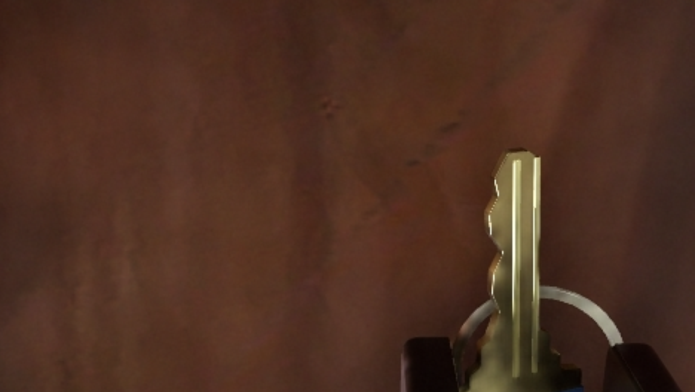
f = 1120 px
far object the spot at pixel (321, 382) vs the spot at pixel (489, 285): the spot at pixel (321, 382)
larger camera distance the spot at pixel (517, 276) or the spot at pixel (596, 167): the spot at pixel (596, 167)
the spot at pixel (290, 67) distance from viewpoint: 18.1 cm
range the spot at pixel (290, 67) to the spot at pixel (321, 382): 5.7 cm
the spot at pixel (596, 167)–the spot at pixel (536, 43) distance: 2.3 cm
